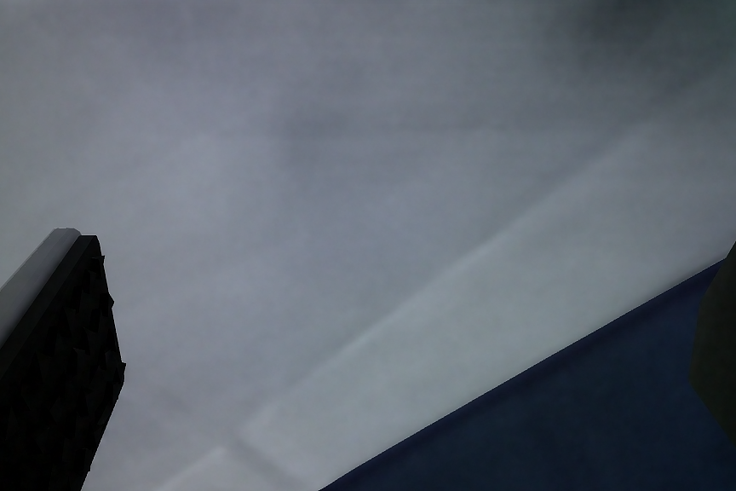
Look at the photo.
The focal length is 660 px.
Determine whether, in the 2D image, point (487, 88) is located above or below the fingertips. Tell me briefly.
In the 2D image, point (487, 88) is above the fingertips.
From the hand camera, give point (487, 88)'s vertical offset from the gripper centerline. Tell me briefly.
You need 0.7 cm up.
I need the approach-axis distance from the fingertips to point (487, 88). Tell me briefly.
Approx. 8.8 cm.
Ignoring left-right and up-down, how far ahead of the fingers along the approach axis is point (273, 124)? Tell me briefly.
About 8.6 cm, forward only.
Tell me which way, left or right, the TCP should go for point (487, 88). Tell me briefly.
Looks like right.
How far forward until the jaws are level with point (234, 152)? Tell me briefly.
Something like 8.6 cm.
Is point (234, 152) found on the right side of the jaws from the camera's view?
No
